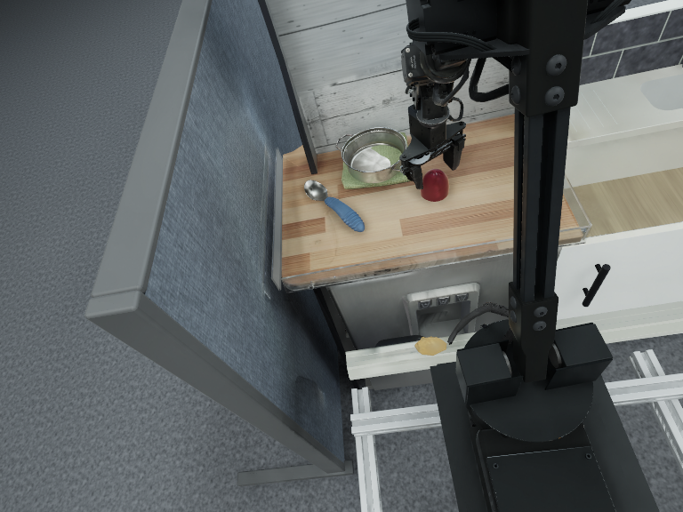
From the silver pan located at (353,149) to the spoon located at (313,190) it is 9.4 cm.
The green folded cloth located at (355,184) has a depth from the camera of 65.7 cm.
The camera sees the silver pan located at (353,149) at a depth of 68.8 cm.
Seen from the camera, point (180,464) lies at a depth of 107.9 cm.
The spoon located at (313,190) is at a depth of 67.6 cm.
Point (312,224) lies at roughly 64.1 cm from the camera.
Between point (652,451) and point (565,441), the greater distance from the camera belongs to point (652,451).
